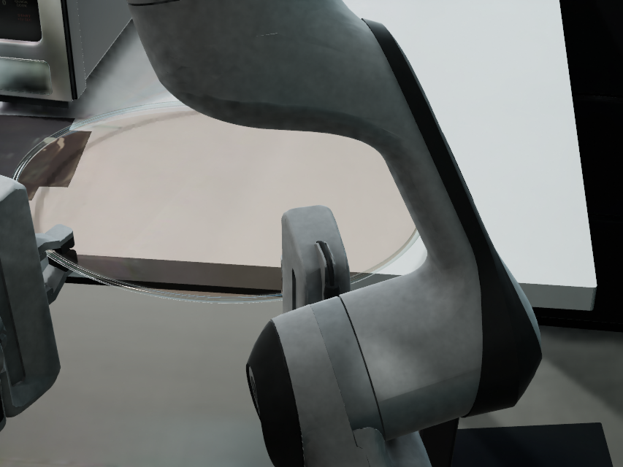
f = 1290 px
Tell me the distance from the viewpoint to the spot at pixel column 257, row 425. Answer in a sentence.
The range from the camera to the spot at pixel column 257, row 425 is 2.02 m.

Tell me the distance between the camera and the spot at pixel column 527, row 282. Answer in a sentence.
The estimated depth of the spot at pixel column 527, row 282 from the camera is 1.08 m.

I want to know how far the spot at pixel column 19, row 303 is from the spot at pixel column 388, row 163. Answer in a sentence.
Measured in 3D, the distance from the spot at pixel column 19, row 303 to the spot at pixel column 388, row 163 is 0.36 m.

Figure out the depth difference between the spot at pixel column 589, row 174 and the closer spot at pixel column 436, row 109
Answer in a sentence.
The difference in camera distance, the spot at pixel column 589, row 174 minus the spot at pixel column 436, row 109, is 0.69 m.

How far away does the spot at pixel column 19, row 303 sit from the point where this was shot? Answer in a sentence.
The spot at pixel column 19, row 303 is at a depth of 0.99 m.

distance camera the spot at pixel column 465, row 125
Answer in a sentence.
The camera's distance to the spot at pixel column 465, row 125 comes out to 1.29 m.

Camera distance of the spot at pixel column 388, row 163? Answer in a sentence.
The camera's distance to the spot at pixel column 388, row 163 comes out to 0.77 m.

